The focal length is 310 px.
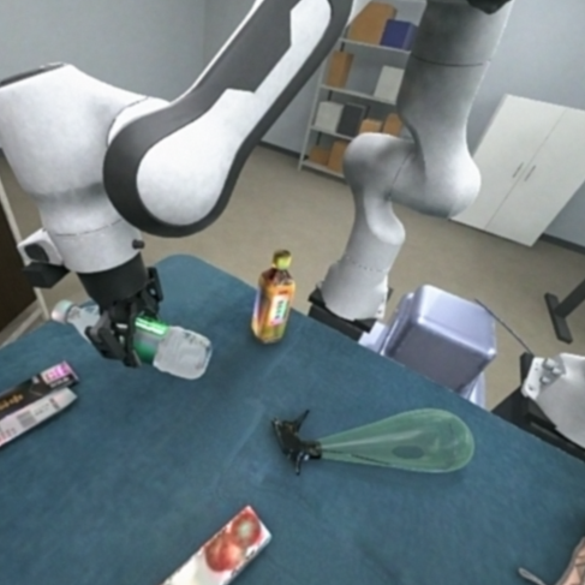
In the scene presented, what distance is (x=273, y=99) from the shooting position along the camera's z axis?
0.793 feet

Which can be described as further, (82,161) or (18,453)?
(18,453)

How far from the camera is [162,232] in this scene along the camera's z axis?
0.822 feet

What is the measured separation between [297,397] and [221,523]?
233 mm

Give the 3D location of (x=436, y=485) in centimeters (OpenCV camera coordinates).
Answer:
(22.3, 30.6, 53.0)

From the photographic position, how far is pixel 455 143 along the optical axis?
20.73 inches

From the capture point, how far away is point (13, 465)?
1.283 ft

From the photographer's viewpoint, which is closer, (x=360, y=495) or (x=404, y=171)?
(x=360, y=495)

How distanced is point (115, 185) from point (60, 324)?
0.510m

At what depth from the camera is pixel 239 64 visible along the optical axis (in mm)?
217

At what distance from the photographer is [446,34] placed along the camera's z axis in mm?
421

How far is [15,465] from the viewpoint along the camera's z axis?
392 mm

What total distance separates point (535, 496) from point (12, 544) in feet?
2.471

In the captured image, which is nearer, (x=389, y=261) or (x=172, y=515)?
(x=172, y=515)

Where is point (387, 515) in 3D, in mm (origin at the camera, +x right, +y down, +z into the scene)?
(132, 323, 476)

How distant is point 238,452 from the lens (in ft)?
1.593

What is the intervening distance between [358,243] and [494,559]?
54.0 centimetres
